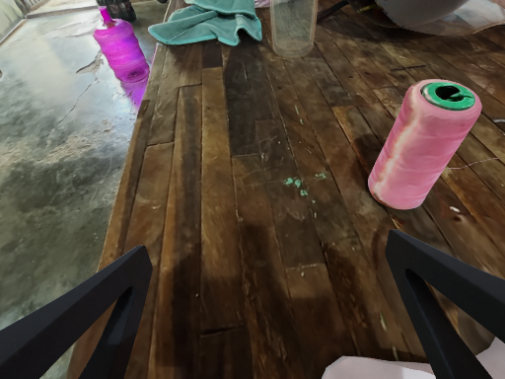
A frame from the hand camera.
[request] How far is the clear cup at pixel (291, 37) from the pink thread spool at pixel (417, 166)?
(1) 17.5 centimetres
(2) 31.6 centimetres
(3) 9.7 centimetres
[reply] (2)
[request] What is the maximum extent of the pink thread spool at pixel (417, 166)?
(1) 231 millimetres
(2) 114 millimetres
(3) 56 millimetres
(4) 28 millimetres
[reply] (2)
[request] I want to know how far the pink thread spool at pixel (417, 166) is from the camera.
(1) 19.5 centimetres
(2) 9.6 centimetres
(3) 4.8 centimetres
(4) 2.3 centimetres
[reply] (1)
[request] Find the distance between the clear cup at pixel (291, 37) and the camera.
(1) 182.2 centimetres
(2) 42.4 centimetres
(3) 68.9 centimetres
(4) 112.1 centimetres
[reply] (2)
